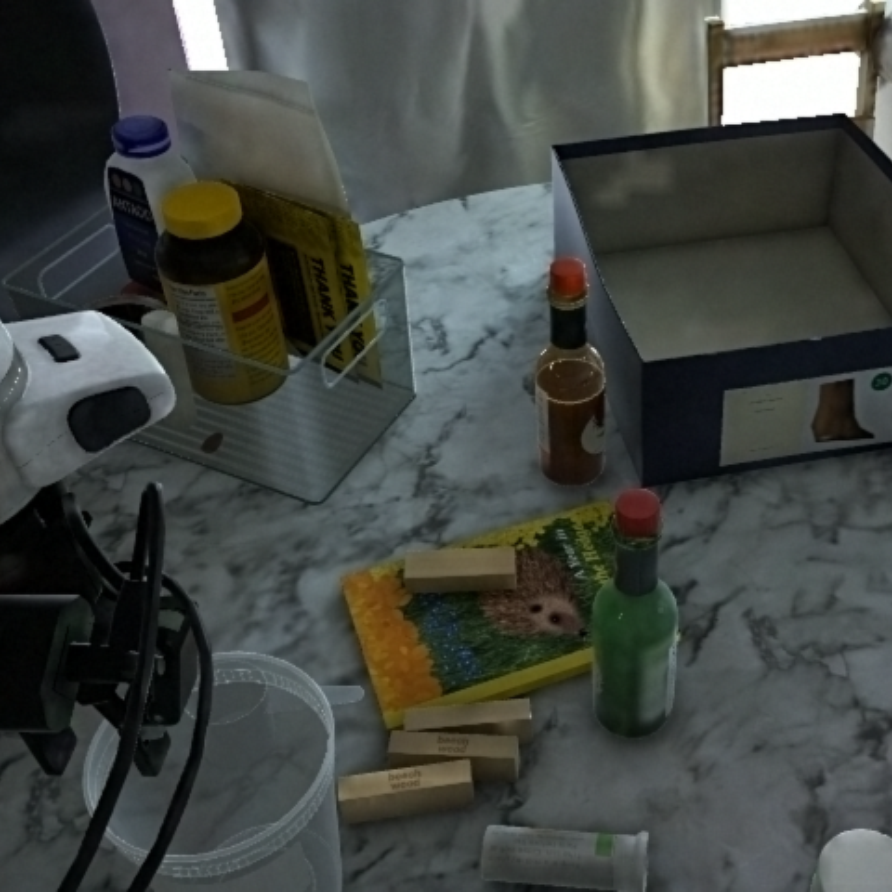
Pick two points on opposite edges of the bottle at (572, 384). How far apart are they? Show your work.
True size ≈ 4.8 cm
Endpoints: (535, 384), (605, 384)
Size in pixels = 605 - 535 = 70 px
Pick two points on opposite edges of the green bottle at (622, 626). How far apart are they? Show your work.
True size ≈ 4.8 cm
Endpoints: (592, 626), (677, 626)
Size in pixels = 677 - 592 = 85 px
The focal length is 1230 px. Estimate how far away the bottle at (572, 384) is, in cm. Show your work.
Distance from the camera = focal length · true size / size in pixels = 1230 · 4.8 / 70 = 84.3 cm
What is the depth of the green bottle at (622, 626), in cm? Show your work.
Distance from the camera = focal length · true size / size in pixels = 1230 · 4.8 / 85 = 69.5 cm
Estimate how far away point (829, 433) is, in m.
0.912
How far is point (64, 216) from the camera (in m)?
1.712
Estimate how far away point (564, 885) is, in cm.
66.1
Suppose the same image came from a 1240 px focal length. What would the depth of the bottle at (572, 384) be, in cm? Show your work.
Distance from the camera = focal length · true size / size in pixels = 1240 · 4.8 / 70 = 85.0 cm
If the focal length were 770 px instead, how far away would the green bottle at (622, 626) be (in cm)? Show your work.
Distance from the camera = focal length · true size / size in pixels = 770 · 4.8 / 85 = 43.5 cm
